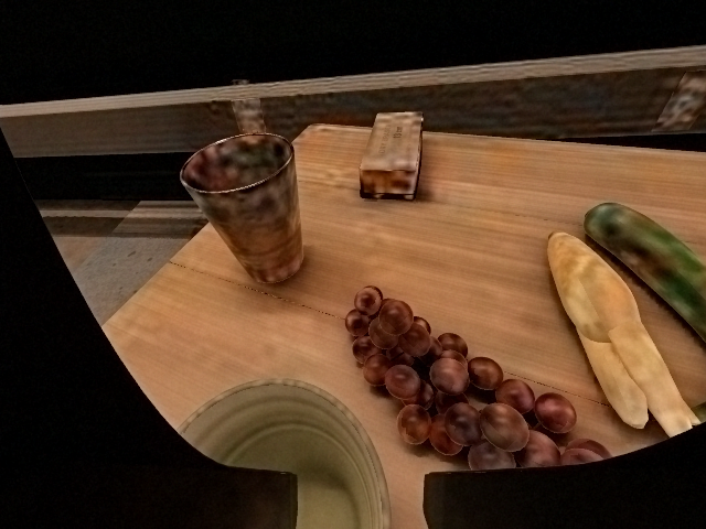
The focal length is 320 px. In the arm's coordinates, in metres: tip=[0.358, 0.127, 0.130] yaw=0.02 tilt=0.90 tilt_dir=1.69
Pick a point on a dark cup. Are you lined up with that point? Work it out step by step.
Dark cup: at (265, 173)
Where the gripper would land, going straight down: (367, 509)
Gap right in the picture ≈ -0.061 m
Gap up in the picture ≈ 0.208 m
Picture right, in the arm's axes = (cos(yaw), sin(yaw)) = (cos(0.02), sin(0.02)) = (1.000, 0.020)
Picture up, in the arm's axes = (-sin(yaw), cos(yaw)) = (-0.020, 1.000)
Move = gap right × picture right + gap up × picture up = -0.061 × (1.000, 0.020) + 0.208 × (-0.020, 1.000) = (-0.065, 0.207) m
Goal = tip + move = (0.358, 0.127) + (-0.065, 0.207) = (0.293, 0.334) m
Length of the move = √((-0.065)² + 0.207²) = 0.217 m
Lined up (within 0.02 m)? 0.217 ≥ 0.02, so no
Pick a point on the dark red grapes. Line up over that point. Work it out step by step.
Dark red grapes: at (449, 427)
Where the gripper would land, going straight down: (367, 509)
Gap right in the picture ≈ 0.041 m
Gap up in the picture ≈ 0.031 m
Picture right, in the arm's axes = (cos(yaw), sin(yaw)) = (cos(0.02), sin(0.02)) = (1.000, 0.020)
Picture up, in the arm's axes = (-sin(yaw), cos(yaw)) = (-0.020, 1.000)
Move = gap right × picture right + gap up × picture up = 0.041 × (1.000, 0.020) + 0.031 × (-0.020, 1.000) = (0.040, 0.032) m
Goal = tip + move = (0.358, 0.127) + (0.040, 0.032) = (0.398, 0.159) m
Length of the move = √(0.040² + 0.032²) = 0.051 m
Lined up before the move (within 0.02 m)? 0.051 ≥ 0.02, so no
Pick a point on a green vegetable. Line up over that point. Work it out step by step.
Green vegetable: at (621, 233)
Where the gripper would land, going straight down: (367, 509)
Gap right in the picture ≈ 0.188 m
Gap up in the picture ≈ 0.151 m
Picture right, in the arm's axes = (cos(yaw), sin(yaw)) = (cos(0.02), sin(0.02)) = (1.000, 0.020)
Picture up, in the arm's axes = (-sin(yaw), cos(yaw)) = (-0.020, 1.000)
Move = gap right × picture right + gap up × picture up = 0.188 × (1.000, 0.020) + 0.151 × (-0.020, 1.000) = (0.185, 0.155) m
Goal = tip + move = (0.358, 0.127) + (0.185, 0.155) = (0.543, 0.282) m
Length of the move = √(0.185² + 0.155²) = 0.241 m
Lined up before the move (within 0.02 m)? 0.241 ≥ 0.02, so no
